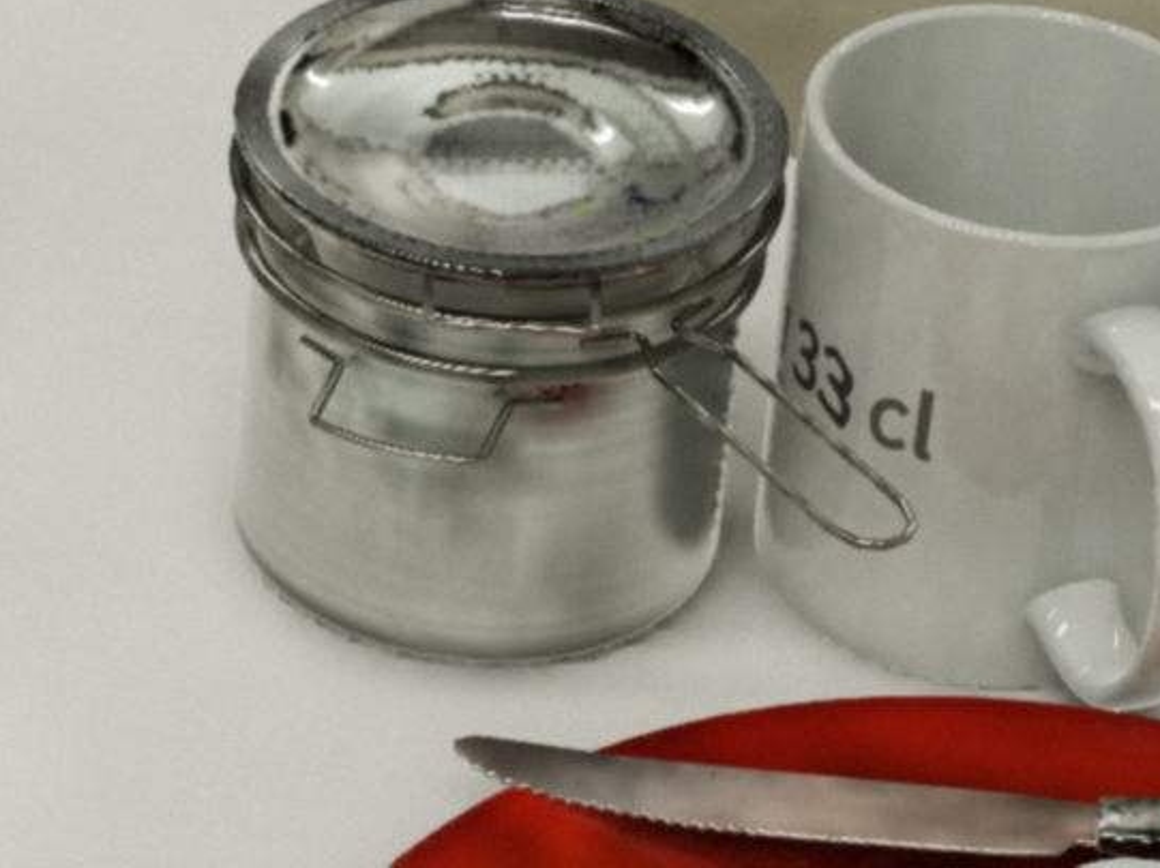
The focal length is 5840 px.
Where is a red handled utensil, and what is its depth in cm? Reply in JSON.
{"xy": [848, 813], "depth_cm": 98.0}
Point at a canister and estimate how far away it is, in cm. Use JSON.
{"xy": [549, 511], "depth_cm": 103.1}
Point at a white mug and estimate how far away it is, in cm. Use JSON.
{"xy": [963, 303], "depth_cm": 101.4}
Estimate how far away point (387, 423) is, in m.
1.02
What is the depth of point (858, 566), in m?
1.05
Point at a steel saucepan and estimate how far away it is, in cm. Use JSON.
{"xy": [286, 249], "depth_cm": 101.8}
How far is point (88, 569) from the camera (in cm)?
106.4
